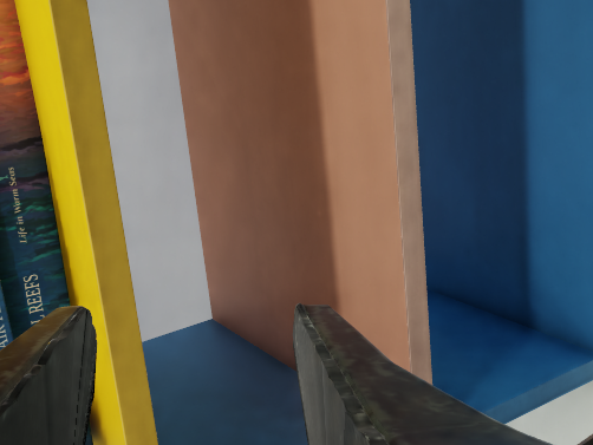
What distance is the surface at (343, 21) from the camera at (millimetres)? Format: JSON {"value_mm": 340}
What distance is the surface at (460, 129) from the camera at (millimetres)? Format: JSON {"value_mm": 488}
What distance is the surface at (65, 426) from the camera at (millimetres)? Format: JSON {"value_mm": 125}
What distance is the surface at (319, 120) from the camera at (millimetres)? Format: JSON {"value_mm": 373}
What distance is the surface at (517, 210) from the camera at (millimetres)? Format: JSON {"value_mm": 465}
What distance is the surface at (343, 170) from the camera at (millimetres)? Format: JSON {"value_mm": 367}
